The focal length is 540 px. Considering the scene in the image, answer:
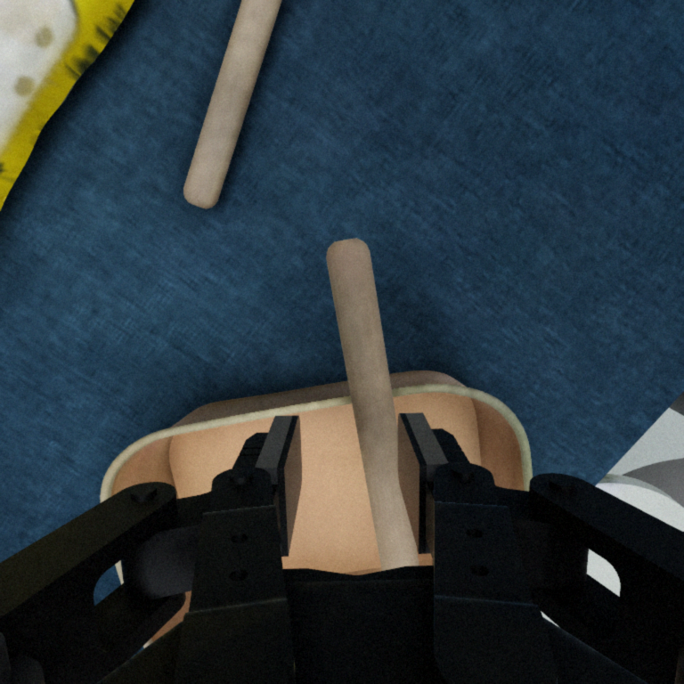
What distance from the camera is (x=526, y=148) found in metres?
0.232

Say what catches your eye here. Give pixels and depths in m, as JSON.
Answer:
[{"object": "wooden drumstick", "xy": [255, 33], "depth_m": 0.212}]

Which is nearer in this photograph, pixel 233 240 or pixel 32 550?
pixel 32 550

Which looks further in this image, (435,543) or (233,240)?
(233,240)

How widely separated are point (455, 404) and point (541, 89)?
142 millimetres

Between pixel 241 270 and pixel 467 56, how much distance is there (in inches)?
5.22

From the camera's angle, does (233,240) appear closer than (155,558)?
No

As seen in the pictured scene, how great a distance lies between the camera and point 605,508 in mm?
97

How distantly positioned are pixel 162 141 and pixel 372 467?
0.165m

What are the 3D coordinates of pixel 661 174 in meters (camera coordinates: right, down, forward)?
(0.139, -0.073, 0.233)

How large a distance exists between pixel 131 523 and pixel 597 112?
0.237m

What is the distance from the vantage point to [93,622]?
8.8cm

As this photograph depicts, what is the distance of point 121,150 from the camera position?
236mm

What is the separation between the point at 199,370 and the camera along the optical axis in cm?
25.5

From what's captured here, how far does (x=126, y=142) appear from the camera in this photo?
0.770 feet

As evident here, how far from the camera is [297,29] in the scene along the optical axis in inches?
8.84

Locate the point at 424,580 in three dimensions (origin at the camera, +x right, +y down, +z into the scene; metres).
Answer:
(0.012, 0.036, 0.081)

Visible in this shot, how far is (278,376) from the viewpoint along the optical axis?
25.5cm
